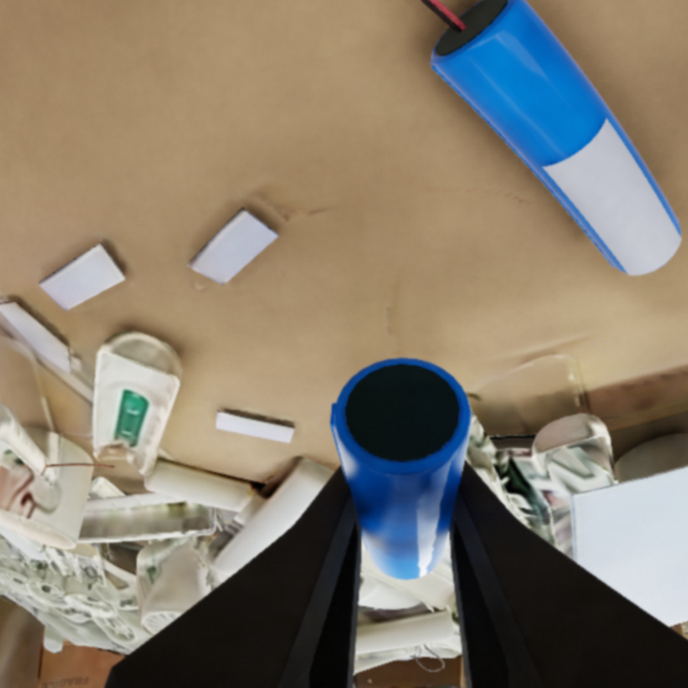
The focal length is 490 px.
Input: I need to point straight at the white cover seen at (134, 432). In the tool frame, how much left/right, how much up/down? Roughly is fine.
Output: 5 in left, then 2 in down.
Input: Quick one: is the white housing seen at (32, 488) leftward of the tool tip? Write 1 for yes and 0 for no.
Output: 1
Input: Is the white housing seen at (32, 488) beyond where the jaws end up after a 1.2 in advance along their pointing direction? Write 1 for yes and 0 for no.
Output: 1
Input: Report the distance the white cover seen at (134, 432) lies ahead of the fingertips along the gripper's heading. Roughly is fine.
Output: 3 in forward.
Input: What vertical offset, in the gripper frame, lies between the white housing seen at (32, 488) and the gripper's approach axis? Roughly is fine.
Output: 3 in down.
